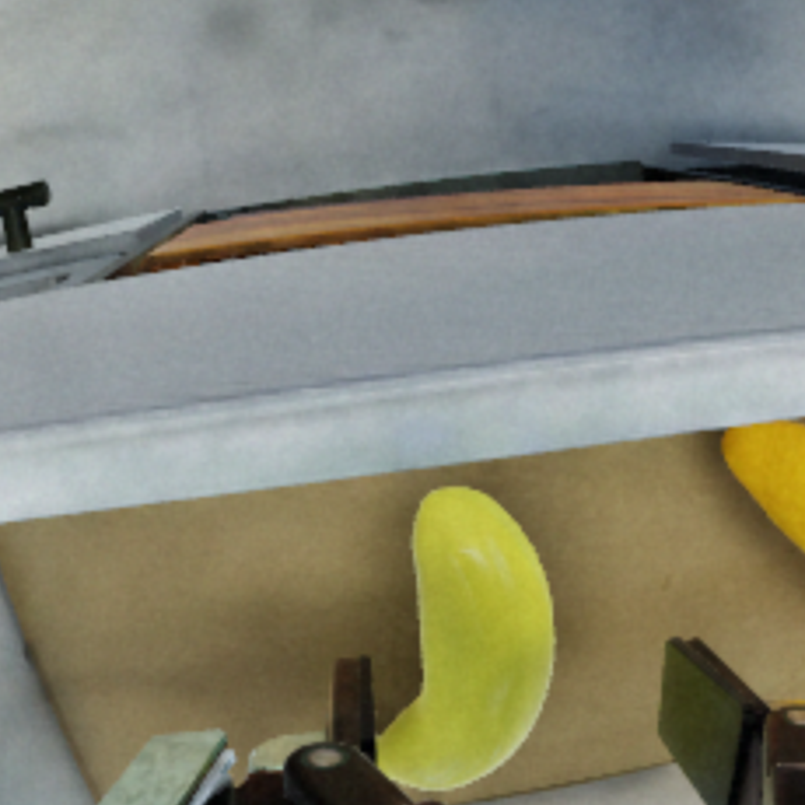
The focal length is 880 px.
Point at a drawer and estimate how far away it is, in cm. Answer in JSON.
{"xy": [29, 260], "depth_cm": 46.1}
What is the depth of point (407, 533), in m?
0.20
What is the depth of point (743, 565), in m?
0.21
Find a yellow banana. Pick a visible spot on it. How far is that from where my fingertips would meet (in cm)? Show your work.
Where the fingertips would meet: pixel (517, 683), depth ≈ 16.7 cm
Yellow banana: pixel (470, 729), depth ≈ 18.7 cm
Ahead = object depth - fingertip depth = 18.7 - 16.7 = 2.0 cm
Right of the fingertips ≈ -0.7 cm
Down from the fingertips ≈ 1.6 cm
Total distance = √(ahead² + right² + down²) = √(2.0² + (-0.7)² + 1.6²) = 2.7 cm
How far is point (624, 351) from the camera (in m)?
0.12
